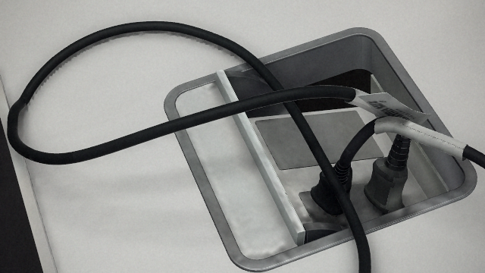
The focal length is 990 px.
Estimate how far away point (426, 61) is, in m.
0.664
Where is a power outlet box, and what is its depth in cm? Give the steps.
Pixel: (265, 229)
Endpoints: (216, 199), (275, 172)
Apparent span = √((275 − 216)² + (199 − 172)²) = 65 px
Real span ≈ 4.0 cm
Depth = focal length × real span ÷ apparent span = 990 × 4.0 ÷ 65 = 60.9 cm
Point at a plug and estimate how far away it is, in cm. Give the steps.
Pixel: (380, 189)
Endpoints: (373, 170), (407, 177)
Apparent span = √((407 − 373)² + (177 − 170)²) = 35 px
Real span ≈ 2.2 cm
Depth = focal length × real span ÷ apparent span = 990 × 2.2 ÷ 35 = 62.2 cm
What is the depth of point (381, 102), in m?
0.562
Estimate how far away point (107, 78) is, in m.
0.683
